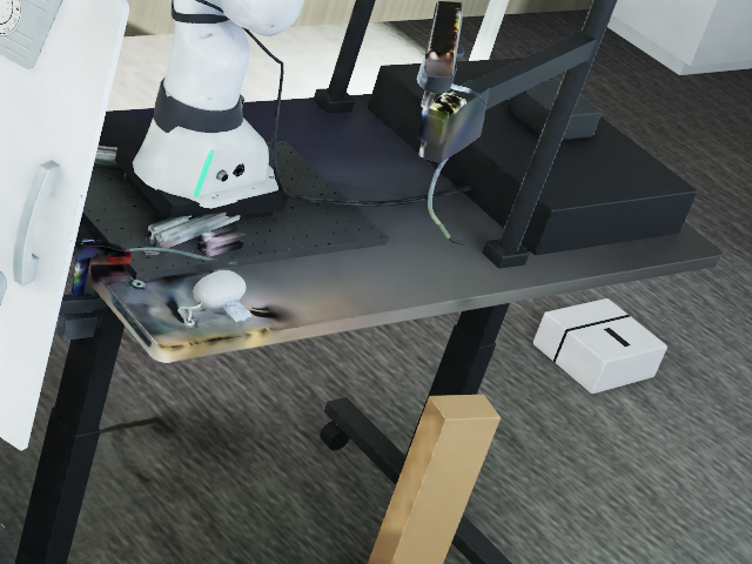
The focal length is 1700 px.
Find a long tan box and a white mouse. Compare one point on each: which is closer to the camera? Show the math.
Long tan box: at (418, 516), depth ≈ 316.0 cm
White mouse: at (216, 291), depth ≈ 234.6 cm
Comparison: 234.6 < 316.0
Closer: white mouse
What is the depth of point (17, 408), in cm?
163.8
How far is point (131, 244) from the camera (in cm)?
240.8
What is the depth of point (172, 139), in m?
2.441
